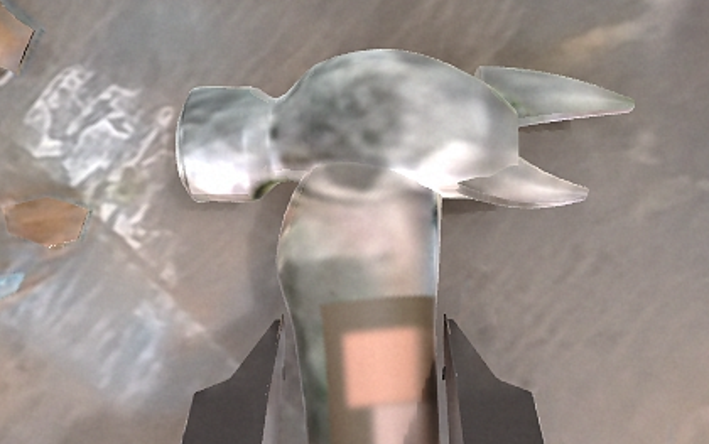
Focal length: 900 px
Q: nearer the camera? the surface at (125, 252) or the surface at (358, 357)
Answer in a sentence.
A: Of the surface at (125, 252) and the surface at (358, 357), nearest the camera position is the surface at (358, 357).
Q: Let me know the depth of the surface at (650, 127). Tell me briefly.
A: Measured from the camera, the surface at (650, 127) is 21.8cm away.
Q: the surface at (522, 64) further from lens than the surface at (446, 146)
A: Yes.
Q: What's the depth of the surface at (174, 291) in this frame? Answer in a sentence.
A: Looking through the camera, the surface at (174, 291) is about 21.7cm away.
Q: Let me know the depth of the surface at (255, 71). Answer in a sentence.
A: Along the camera's viewing axis, the surface at (255, 71) is 21.9cm out.
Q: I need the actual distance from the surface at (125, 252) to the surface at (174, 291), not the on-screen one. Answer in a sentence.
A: The surface at (125, 252) and the surface at (174, 291) sit about 1.5cm from each other.
